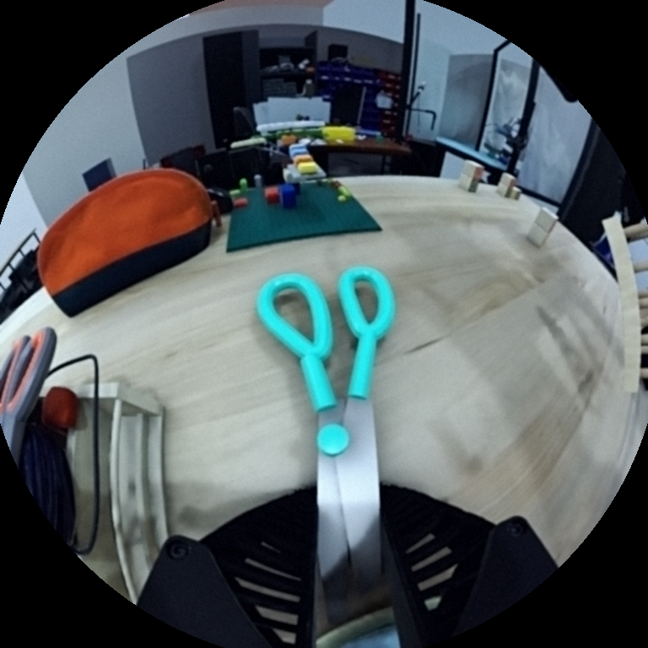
**Question:** Camera distance of the green toy brick baseplate at pixel (292,222), in centimetres? Number only.
**Answer:** 22.9

**Question:** Is the dark coiled cord at pixel (95,445) at less than 3 centimetres from the camera? (Y/N)
**Answer:** N.

**Question:** What is the depth value of point (129,466), in centimetres? Number only.
**Answer:** 8.5

